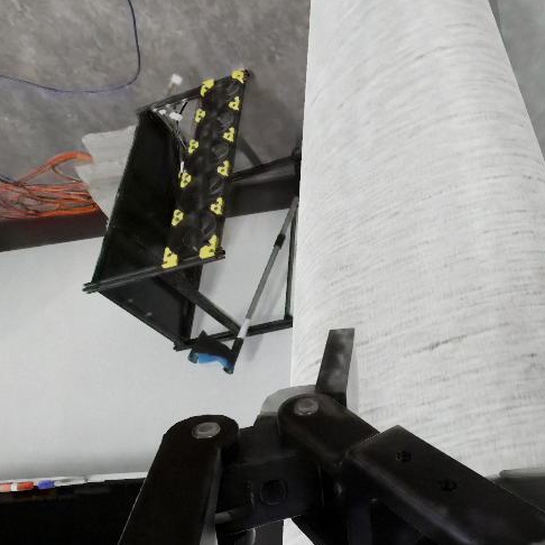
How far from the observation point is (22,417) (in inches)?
70.01

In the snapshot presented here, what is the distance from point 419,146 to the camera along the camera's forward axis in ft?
0.808

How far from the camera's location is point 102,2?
5.061ft

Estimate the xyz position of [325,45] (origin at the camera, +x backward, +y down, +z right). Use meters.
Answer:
(-0.357, -0.140, 0.036)

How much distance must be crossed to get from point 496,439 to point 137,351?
1.665 m

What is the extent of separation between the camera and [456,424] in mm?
174

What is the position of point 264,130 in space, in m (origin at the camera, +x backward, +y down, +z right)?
(-1.814, -0.436, -0.009)

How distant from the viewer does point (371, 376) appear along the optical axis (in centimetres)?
20.3

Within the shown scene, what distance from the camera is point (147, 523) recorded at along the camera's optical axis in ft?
0.296

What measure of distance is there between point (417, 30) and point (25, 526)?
5.199 feet

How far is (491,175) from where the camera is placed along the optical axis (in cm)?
22.0

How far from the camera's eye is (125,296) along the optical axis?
1524 millimetres

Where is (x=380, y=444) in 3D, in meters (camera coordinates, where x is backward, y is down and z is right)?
(-0.091, 0.028, 0.018)

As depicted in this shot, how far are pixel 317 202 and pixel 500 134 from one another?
9.2 centimetres

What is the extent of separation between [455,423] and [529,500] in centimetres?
9.4

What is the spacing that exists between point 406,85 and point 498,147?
65 millimetres

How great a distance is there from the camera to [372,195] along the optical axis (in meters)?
0.250
